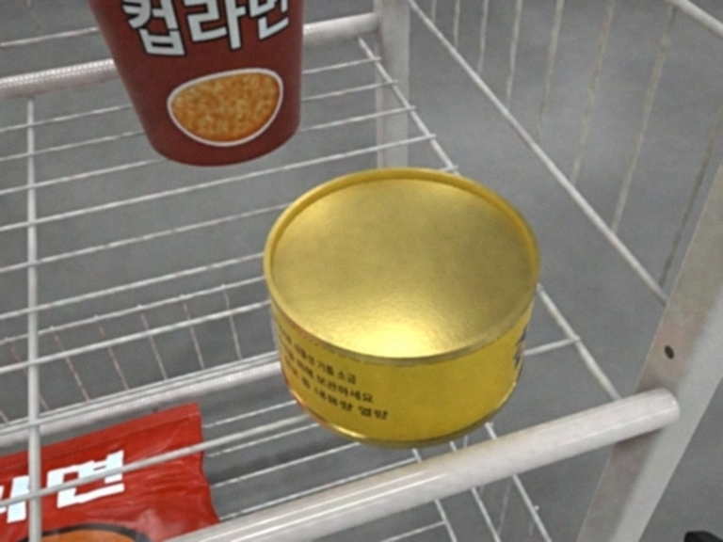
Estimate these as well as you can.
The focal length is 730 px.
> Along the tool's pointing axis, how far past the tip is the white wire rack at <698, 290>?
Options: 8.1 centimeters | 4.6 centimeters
8.1 centimeters
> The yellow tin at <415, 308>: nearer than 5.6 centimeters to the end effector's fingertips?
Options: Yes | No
No
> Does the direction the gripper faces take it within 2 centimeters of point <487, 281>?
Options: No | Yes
No
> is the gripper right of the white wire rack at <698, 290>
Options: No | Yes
No
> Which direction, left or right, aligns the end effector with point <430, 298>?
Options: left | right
right
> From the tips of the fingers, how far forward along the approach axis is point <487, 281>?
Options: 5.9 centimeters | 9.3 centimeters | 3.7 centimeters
9.3 centimeters
